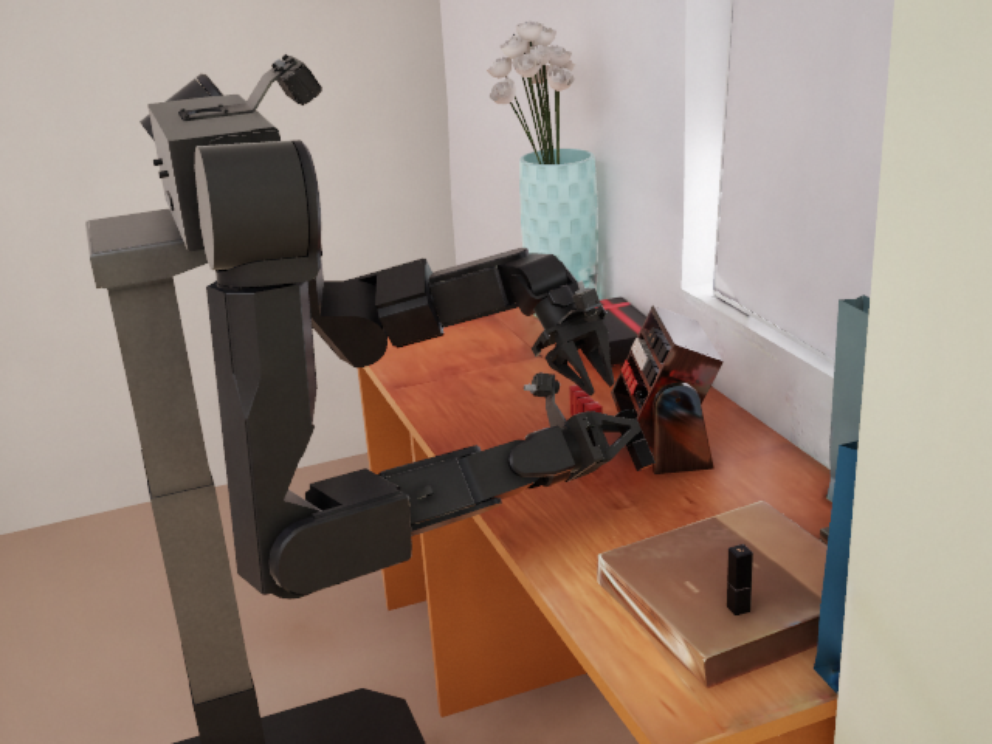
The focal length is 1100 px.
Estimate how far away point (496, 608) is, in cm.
220.1
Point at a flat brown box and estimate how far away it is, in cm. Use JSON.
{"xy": [732, 667], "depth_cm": 119.0}
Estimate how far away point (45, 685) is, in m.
2.422
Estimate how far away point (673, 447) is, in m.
1.600
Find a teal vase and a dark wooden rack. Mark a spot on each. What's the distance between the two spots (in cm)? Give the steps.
Teal vase: at (572, 219), depth ≈ 211.3 cm
Dark wooden rack: at (662, 408), depth ≈ 157.3 cm
Difference across the image ≈ 35.6 cm
Depth difference = 211.3 − 157.3 = 54.0 cm
Straight-line distance = √(difference across the image² + depth difference²) = √(35.6² + 54.0²) = 64.7 cm
